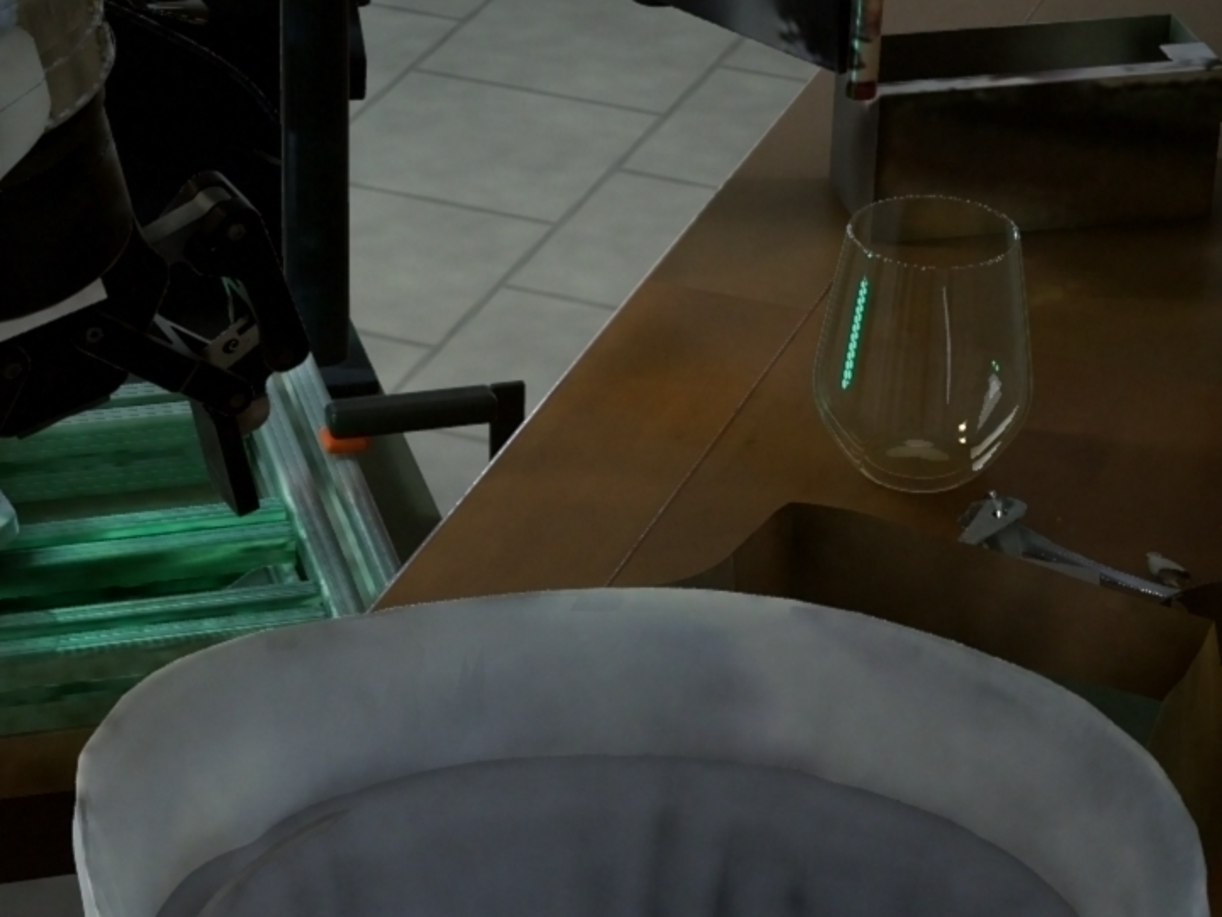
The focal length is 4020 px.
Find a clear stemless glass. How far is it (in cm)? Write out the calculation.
Location: (932, 331)
Edge pixels: (923, 195), (923, 492)
Apparent size = 492 - 195 = 297 px
Physical size: about 12.3 cm
Depth = focal length * physical size / apparent size = 4020 * 12.3 / 297 = 166.5 cm
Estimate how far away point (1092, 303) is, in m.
1.823
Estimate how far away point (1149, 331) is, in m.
1.797
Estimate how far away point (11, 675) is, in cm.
167.2
